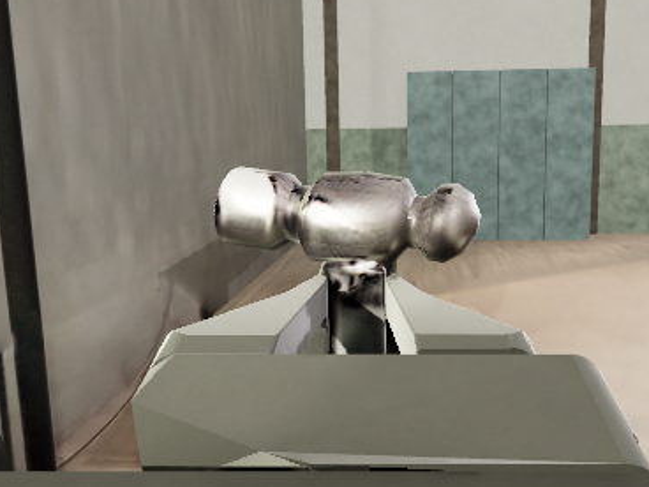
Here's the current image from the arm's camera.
- Tell me the distance from the viewpoint to the small silver hammer near column 351, row 246. Reply in plain English.
- I'd say 0.15 metres.
- how far behind the surface at column 623, row 429, depth-wise, is the surface at column 237, row 175? Reply in plain English.
- Estimated 0.09 metres.
- For this image, determine the depth of the surface at column 163, row 355. Reply in plain English.
- 0.10 metres.
- Is the tall black pole near column 11, row 142 more than 0.7 metres from where the picture was taken?
- yep
- Give an estimate of the distance between the tall black pole near column 11, row 142 and the small silver hammer near column 351, row 246. Reply in plain English.
- 1.43 metres or so.
- For my depth test, please say which of the surface at column 593, row 399 and the surface at column 261, row 311 is the farther object. Reply in plain English.
- The surface at column 261, row 311 is deeper.
- Please estimate how far the surface at column 261, row 311 lies from the surface at column 237, row 175. Reply in plain English.
- Somewhere around 0.06 metres.
